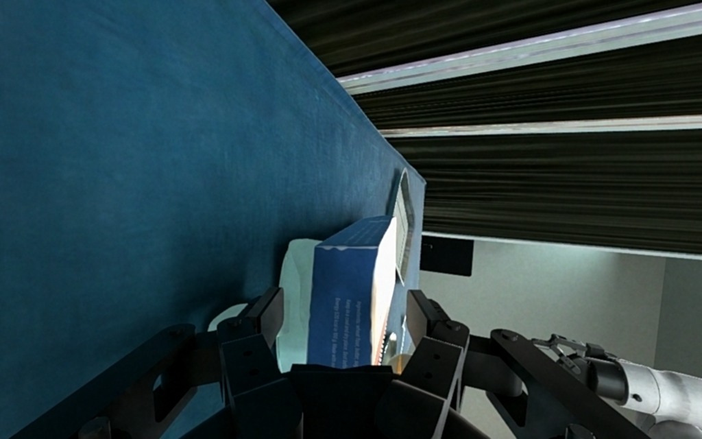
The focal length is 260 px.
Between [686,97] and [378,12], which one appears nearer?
[378,12]

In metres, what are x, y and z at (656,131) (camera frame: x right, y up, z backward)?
(0.838, 0.242, -0.727)

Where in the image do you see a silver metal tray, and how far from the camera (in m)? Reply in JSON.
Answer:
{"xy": [402, 215], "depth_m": 0.638}

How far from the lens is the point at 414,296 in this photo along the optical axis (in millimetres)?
134

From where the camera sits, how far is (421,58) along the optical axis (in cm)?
43.3

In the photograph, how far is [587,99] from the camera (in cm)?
60.3

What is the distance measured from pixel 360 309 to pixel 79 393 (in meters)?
0.115

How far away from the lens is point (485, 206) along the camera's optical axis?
3.478ft

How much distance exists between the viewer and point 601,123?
740 mm

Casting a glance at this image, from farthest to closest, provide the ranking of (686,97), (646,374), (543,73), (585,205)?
(585,205) → (686,97) → (646,374) → (543,73)

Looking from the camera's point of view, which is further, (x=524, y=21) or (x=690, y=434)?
(x=690, y=434)

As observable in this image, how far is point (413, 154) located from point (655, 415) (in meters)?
0.889

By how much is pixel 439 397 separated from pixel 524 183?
3.551 ft

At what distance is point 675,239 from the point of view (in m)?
0.902

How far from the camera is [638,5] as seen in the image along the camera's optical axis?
12.48 inches

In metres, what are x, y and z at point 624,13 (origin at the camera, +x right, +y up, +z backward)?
(0.341, 0.257, -0.330)

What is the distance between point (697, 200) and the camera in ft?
2.642

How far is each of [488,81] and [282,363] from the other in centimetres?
58.5
